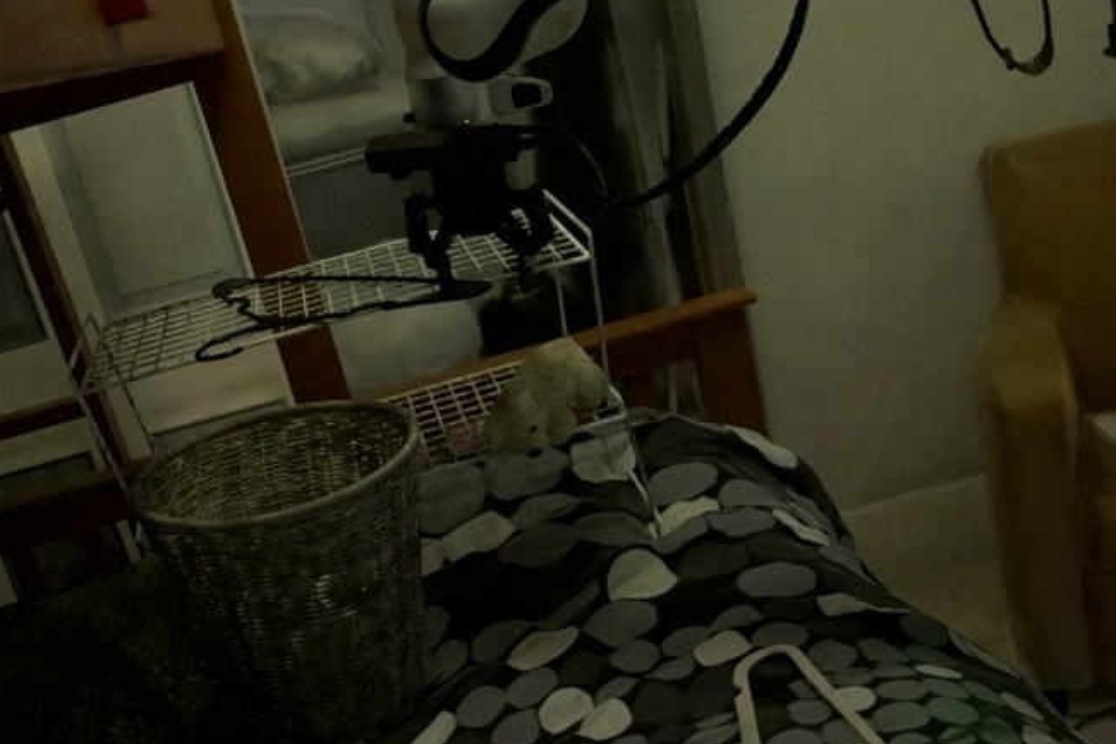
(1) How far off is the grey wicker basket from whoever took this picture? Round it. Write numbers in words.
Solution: four feet
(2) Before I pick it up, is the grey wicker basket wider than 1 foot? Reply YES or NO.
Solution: NO
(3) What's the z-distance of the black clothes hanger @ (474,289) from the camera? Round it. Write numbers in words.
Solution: four feet
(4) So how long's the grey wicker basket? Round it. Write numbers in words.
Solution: one foot
